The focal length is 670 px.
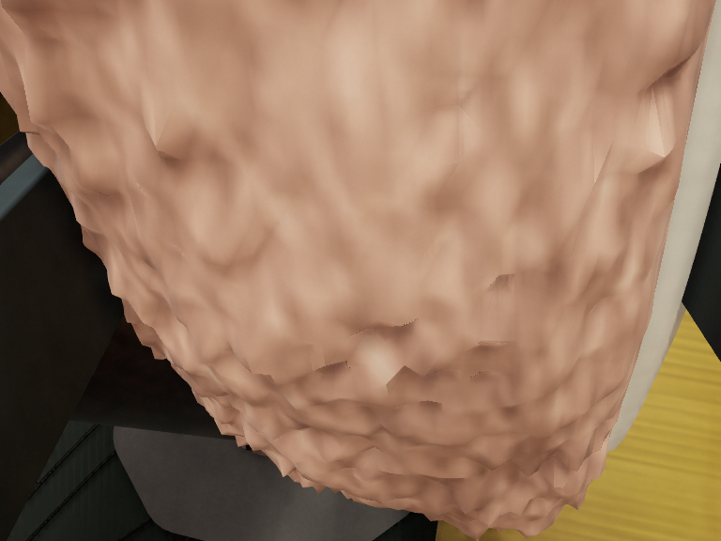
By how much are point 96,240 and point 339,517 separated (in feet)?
3.190

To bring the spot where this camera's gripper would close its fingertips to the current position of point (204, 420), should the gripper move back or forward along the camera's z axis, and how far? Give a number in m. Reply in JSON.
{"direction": "forward", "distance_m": 0.442}

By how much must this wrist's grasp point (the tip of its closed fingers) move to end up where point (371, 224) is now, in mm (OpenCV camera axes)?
(-2, 6, -25)

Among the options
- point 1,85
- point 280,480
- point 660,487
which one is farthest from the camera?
point 280,480

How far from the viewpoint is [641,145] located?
4.9cm

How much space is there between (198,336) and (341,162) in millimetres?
28

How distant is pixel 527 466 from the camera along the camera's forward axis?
7.9 centimetres

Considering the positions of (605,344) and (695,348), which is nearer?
(605,344)

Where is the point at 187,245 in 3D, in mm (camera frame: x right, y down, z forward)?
(-15, -2, 59)

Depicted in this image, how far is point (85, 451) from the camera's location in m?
1.040

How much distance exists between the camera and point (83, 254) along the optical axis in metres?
0.069

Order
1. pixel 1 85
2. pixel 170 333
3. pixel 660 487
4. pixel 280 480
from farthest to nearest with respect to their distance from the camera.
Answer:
pixel 280 480 → pixel 660 487 → pixel 170 333 → pixel 1 85

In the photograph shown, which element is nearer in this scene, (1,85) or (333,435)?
(1,85)

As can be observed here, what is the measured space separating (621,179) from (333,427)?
1.65 inches

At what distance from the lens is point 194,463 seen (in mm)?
1006

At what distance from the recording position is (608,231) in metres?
0.054

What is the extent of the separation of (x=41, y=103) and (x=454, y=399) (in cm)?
4.5

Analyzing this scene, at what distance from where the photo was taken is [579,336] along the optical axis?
6.2 centimetres

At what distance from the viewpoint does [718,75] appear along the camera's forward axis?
5.6cm

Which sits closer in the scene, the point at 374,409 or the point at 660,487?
the point at 374,409

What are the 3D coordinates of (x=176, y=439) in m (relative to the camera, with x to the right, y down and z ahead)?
(-0.280, 0.256, 1.018)

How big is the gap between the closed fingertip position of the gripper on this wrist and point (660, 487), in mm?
247

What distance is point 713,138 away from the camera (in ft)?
0.196

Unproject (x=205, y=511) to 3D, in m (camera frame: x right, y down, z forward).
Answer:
(-0.229, 0.354, 0.986)

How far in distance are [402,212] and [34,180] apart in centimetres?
3.4

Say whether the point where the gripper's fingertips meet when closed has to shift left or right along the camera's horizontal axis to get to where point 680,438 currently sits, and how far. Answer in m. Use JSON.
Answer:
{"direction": "right", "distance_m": 0.129}

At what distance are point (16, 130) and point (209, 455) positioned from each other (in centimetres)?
87.6
